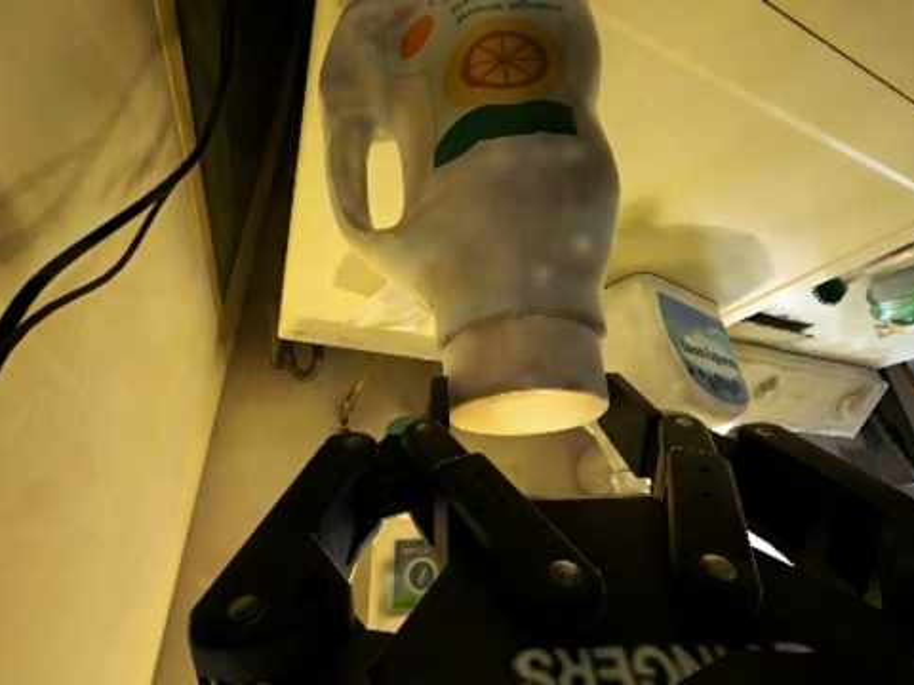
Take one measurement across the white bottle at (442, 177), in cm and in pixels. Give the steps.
True span ≈ 12.5 cm
Opposite edges: (327, 188), (614, 161)
Apparent span = √((614 - 327)² + (188 - 161)²) = 288 px
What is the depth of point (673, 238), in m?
0.495
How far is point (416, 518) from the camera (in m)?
0.115
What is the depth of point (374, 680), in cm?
6.2
